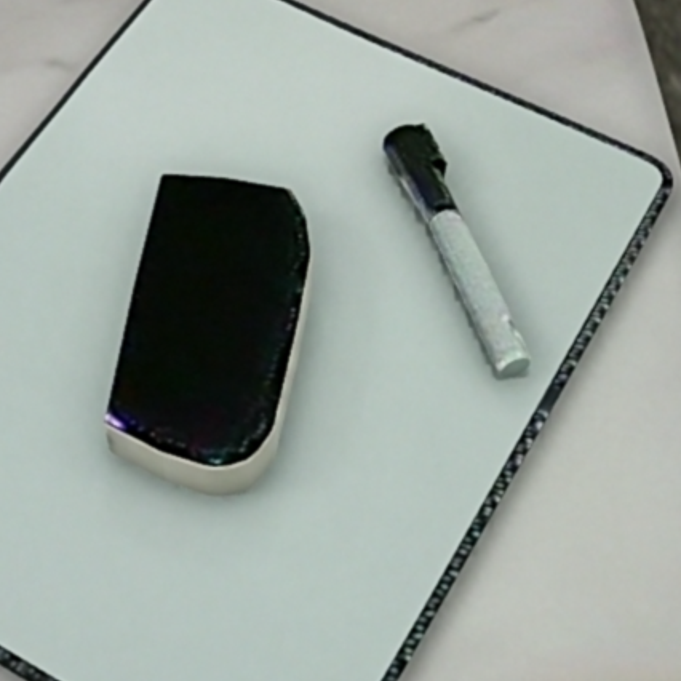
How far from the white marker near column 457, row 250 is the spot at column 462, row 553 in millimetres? ~115 mm
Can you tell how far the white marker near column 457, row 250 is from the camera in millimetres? ~594 mm
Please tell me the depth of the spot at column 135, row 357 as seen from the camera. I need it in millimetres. ~553 mm
